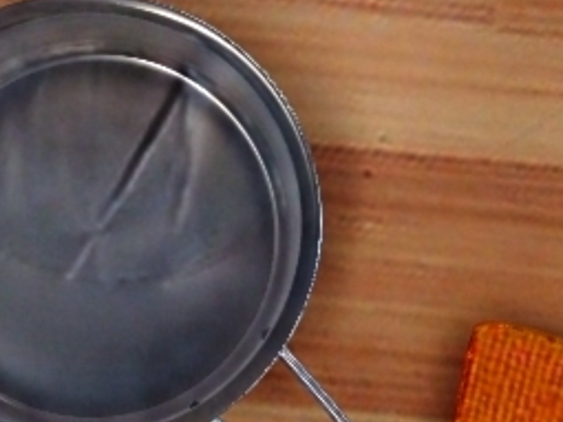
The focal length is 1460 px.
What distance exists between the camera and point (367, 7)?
0.345m

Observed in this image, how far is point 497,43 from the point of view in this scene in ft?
1.134

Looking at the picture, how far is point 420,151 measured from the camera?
341 mm

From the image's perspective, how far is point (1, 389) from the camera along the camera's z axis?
0.327 meters

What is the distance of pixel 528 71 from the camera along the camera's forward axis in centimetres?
34.5

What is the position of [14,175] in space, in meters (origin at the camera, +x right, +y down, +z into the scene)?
(-0.062, -0.008, 0.333)

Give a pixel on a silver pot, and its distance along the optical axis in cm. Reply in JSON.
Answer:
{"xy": [38, 303], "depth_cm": 33.0}

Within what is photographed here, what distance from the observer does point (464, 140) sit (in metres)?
0.342

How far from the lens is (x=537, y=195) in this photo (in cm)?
34.1

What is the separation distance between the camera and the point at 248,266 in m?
0.334
